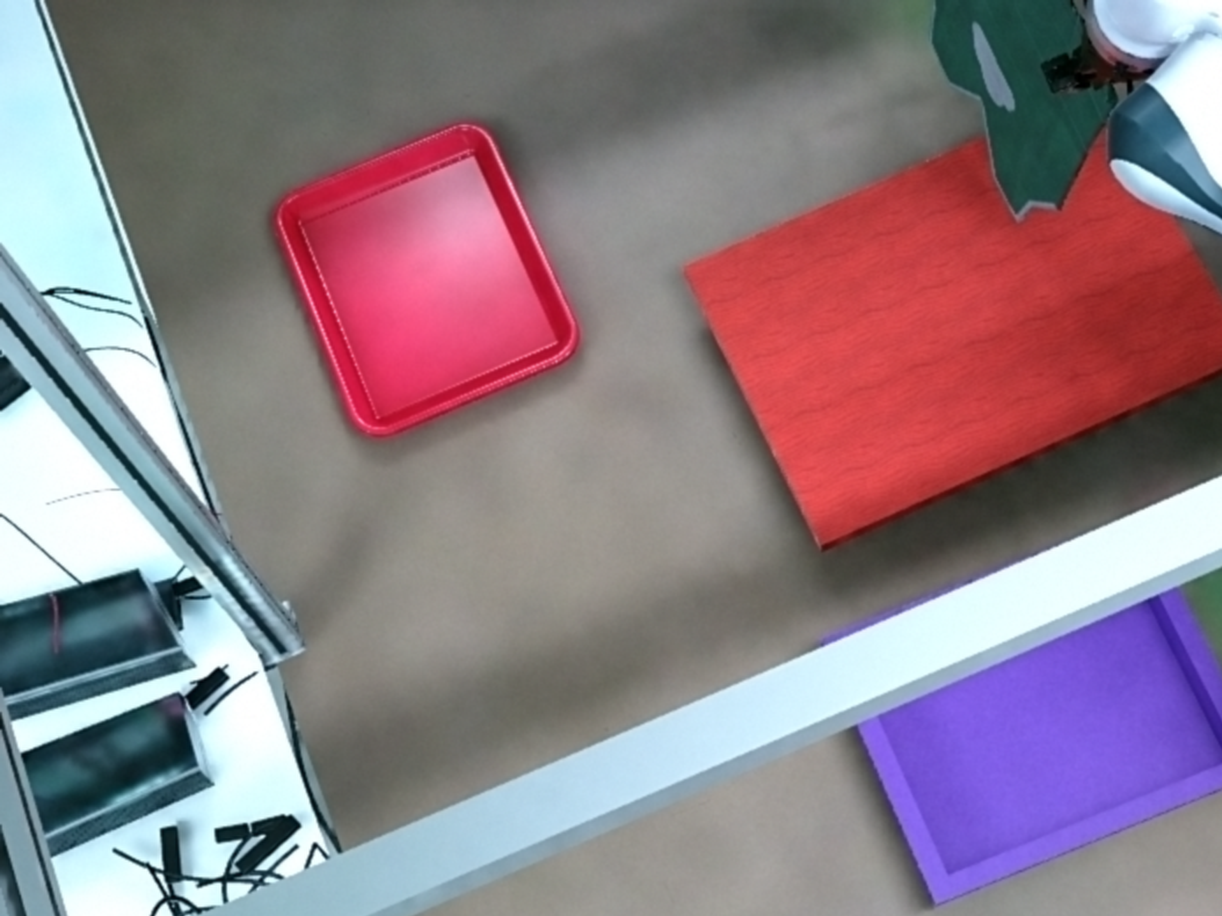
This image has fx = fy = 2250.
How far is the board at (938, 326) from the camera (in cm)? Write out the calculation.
Real size ≈ 49.8 cm
Edge pixels: (750, 410), (1176, 222)
Size in the image = √((1176 − 750)² + (410 − 222)²) = 466 px
Depth = focal length × real size ÷ size in the image = 2250 × 49.8 ÷ 466 = 240.5 cm
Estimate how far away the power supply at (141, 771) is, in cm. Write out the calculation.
Real size ≈ 10.8 cm
Edge pixels: (117, 715), (159, 810)
Size in the image = √((159 − 117)² + (810 − 715)²) = 104 px
Depth = focal length × real size ÷ size in the image = 2250 × 10.8 ÷ 104 = 233.7 cm
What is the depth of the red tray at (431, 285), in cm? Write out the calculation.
Real size ≈ 27.0 cm
Edge pixels: (313, 325), (536, 231)
Size in the image = √((536 − 313)² + (325 − 231)²) = 242 px
Depth = focal length × real size ÷ size in the image = 2250 × 27.0 ÷ 242 = 251.0 cm
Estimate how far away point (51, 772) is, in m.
2.316
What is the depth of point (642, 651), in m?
2.350
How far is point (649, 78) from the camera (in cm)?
261.7
